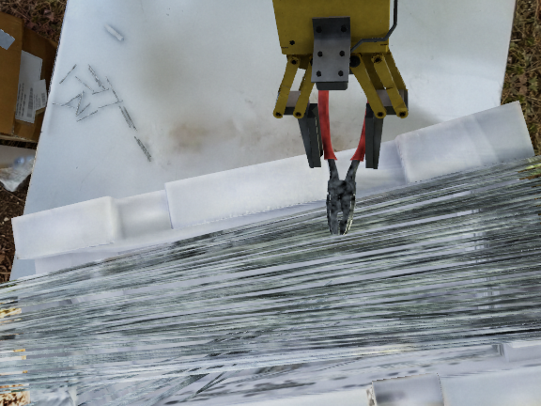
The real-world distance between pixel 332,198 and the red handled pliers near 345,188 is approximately 16 millimeters.
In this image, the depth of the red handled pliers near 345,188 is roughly 468 millimeters.
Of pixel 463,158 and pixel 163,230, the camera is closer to pixel 463,158.
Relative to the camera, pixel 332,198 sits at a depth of 470 millimeters.
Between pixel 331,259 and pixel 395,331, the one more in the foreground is pixel 395,331.
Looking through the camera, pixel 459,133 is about 511 millimeters away.
